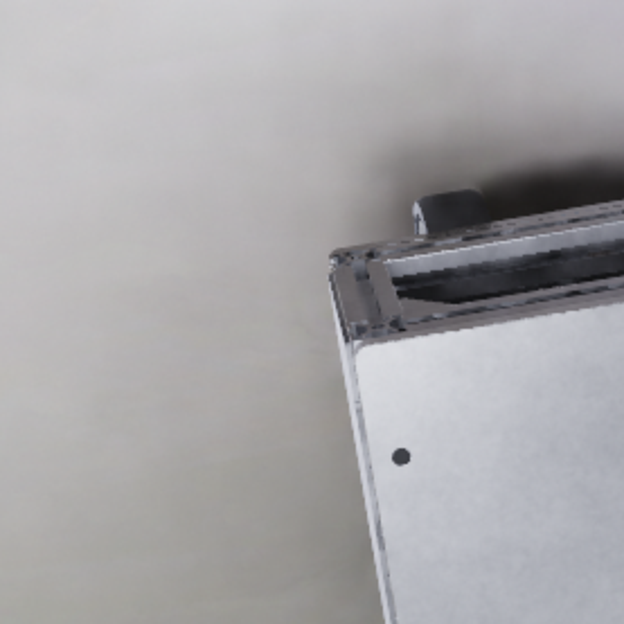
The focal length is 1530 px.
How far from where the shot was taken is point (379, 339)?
0.756 meters

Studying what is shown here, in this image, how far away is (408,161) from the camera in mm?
1142

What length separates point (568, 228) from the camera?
0.879m

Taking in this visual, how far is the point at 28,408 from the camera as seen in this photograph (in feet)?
3.887

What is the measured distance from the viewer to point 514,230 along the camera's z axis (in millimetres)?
896

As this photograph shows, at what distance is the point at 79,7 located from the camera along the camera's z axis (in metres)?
1.091

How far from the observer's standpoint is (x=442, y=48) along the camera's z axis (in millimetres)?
1116

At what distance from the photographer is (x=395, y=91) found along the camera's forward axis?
112.4cm

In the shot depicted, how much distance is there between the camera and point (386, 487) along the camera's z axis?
2.536 ft
